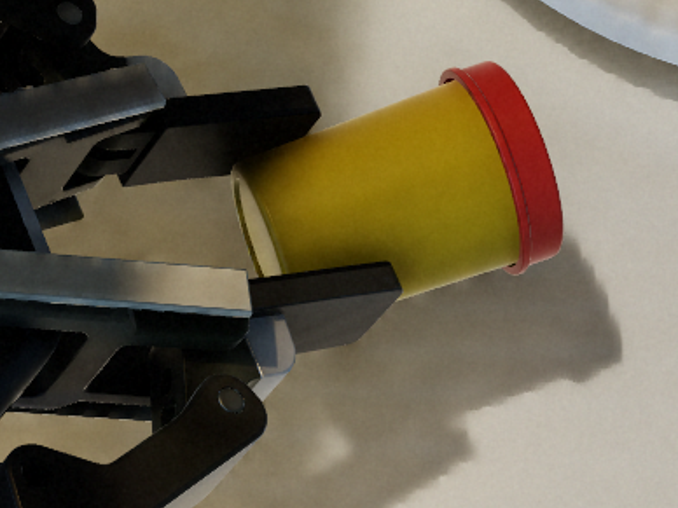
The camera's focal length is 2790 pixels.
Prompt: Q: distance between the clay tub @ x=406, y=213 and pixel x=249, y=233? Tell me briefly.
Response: The distance is about 4.2cm.

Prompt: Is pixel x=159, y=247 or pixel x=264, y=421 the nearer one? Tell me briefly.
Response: Pixel x=264, y=421 is nearer.

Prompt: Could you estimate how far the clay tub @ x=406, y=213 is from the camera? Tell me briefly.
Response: Approximately 54.3cm.

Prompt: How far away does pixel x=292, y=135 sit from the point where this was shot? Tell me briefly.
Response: Looks like 55.7cm.

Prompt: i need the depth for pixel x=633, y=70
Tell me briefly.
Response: Looks like 62.1cm.

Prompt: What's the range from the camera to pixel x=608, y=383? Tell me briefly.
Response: Maybe 59.2cm.

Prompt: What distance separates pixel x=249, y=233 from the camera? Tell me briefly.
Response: Maybe 57.0cm.

